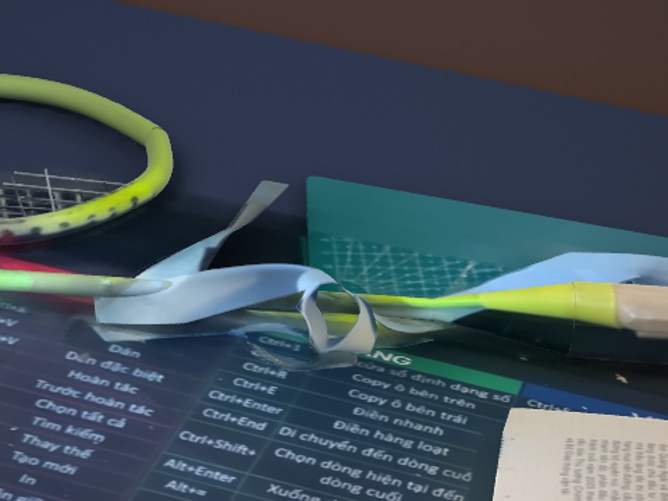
### What is the depth value of the racket at 125,120?
121.6 centimeters

### What is the depth value of pixel 562,304?
108.6 centimeters

### What is the depth value of pixel 326,315?
111.6 centimeters

### What is the depth value of pixel 452,155?
123.9 centimeters

### What is the depth value of pixel 20,283?
108.2 centimeters

### What is the depth value of pixel 562,177?
123.0 centimeters

### Is pixel 163,324 in excess of 50 centimeters from the lens?
Yes

